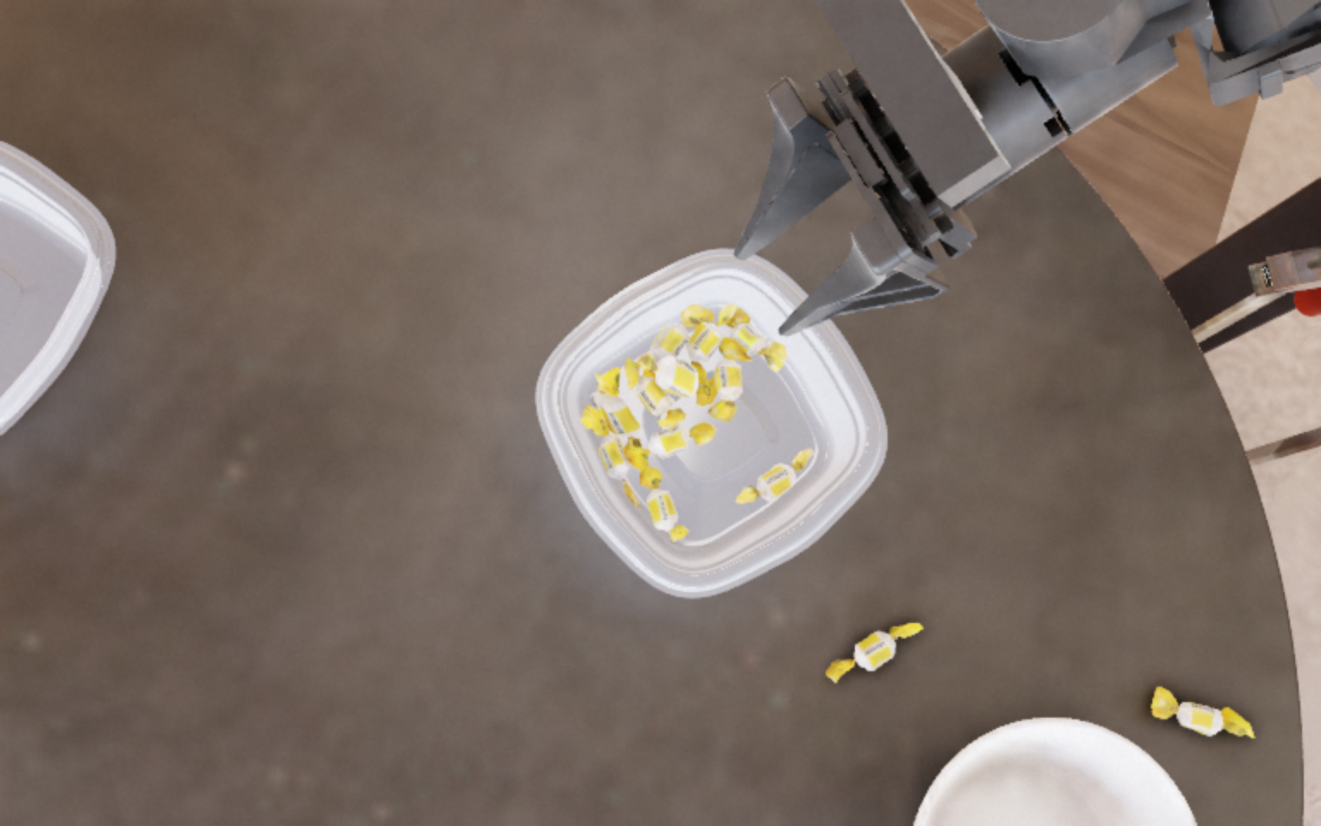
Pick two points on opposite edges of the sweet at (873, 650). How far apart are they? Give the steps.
Actual size ≈ 5.8 cm
Edge pixels: (832, 680), (913, 623)
Size in pixels = √((913 - 832)² + (680 - 623)²) = 99 px
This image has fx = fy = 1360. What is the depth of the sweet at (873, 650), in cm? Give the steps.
Depth = focal length · actual size / size in pixels = 1360 · 5.8 / 99 = 79.7 cm
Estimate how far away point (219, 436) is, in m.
0.800
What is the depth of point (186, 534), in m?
0.788
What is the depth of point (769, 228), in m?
0.637
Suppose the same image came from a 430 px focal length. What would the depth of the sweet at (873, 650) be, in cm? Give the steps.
Depth = focal length · actual size / size in pixels = 430 · 5.8 / 99 = 25.2 cm
